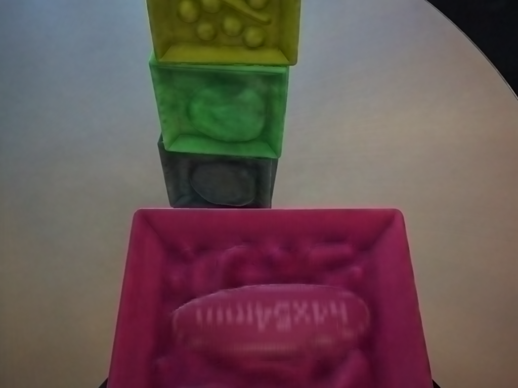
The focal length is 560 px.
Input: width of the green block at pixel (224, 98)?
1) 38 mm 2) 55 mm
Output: 2
